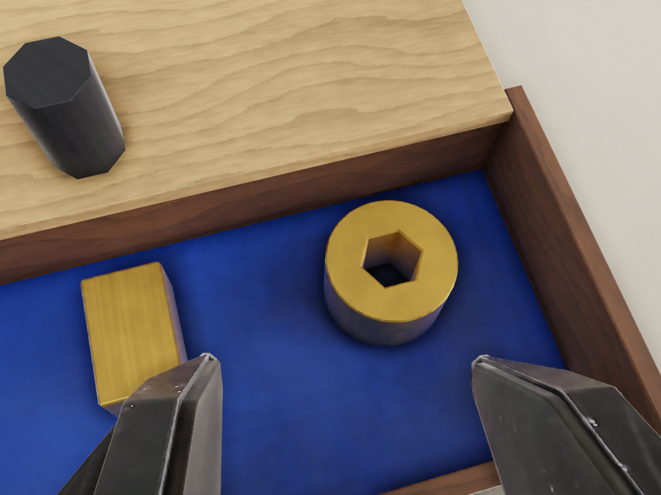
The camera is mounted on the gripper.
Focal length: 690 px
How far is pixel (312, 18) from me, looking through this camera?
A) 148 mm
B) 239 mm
A)

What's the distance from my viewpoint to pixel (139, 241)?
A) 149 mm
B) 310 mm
A)

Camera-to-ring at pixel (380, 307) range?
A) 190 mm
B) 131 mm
B)

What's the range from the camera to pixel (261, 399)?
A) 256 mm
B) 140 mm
B)

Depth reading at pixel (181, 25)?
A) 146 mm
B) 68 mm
A)

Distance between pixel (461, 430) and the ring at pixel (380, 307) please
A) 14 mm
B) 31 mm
B)

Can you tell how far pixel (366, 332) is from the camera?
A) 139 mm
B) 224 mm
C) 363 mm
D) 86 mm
A)

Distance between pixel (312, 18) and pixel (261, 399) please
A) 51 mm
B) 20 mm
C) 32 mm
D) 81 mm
D)

